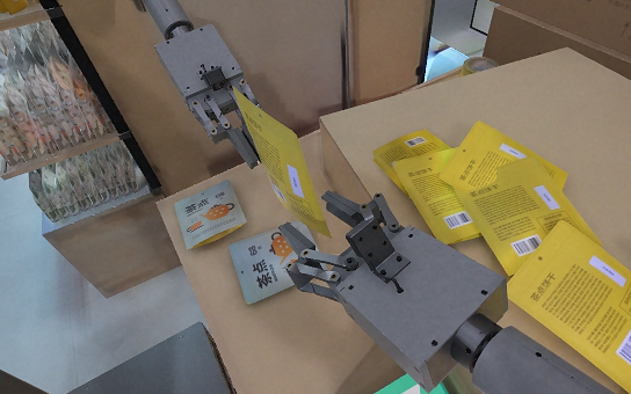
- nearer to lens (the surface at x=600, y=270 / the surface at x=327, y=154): the surface at x=600, y=270
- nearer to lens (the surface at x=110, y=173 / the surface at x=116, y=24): the surface at x=116, y=24
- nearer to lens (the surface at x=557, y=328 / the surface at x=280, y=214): the surface at x=557, y=328
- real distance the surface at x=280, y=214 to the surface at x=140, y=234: 782 mm
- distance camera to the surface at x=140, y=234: 1465 mm
